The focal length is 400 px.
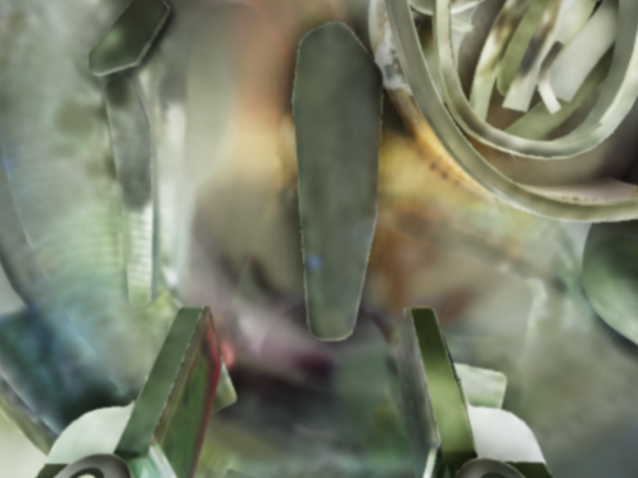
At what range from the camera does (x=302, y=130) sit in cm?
12.9

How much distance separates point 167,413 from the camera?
0.238 ft

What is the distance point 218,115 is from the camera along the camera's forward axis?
142 millimetres

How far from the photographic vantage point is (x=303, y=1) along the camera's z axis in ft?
0.43

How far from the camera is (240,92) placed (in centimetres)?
14.0

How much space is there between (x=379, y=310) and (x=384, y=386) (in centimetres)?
3.0

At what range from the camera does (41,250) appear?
5.52 inches

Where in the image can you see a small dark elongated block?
[116,50]

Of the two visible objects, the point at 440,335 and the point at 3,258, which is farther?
the point at 3,258

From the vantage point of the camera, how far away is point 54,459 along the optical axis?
0.224 ft

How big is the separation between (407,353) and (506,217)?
7.6cm

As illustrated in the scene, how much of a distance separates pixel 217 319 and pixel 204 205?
44mm

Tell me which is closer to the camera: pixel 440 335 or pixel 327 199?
pixel 440 335

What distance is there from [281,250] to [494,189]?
80 millimetres

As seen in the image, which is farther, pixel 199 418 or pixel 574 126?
pixel 574 126

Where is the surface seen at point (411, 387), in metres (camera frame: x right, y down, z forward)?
(0.020, 0.032, 0.085)

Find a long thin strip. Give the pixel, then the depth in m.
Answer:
[140, 226], 0.146 m

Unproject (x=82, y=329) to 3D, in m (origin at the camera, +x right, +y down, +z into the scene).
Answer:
(-0.083, 0.032, 0.145)

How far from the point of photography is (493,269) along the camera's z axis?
14.3 centimetres
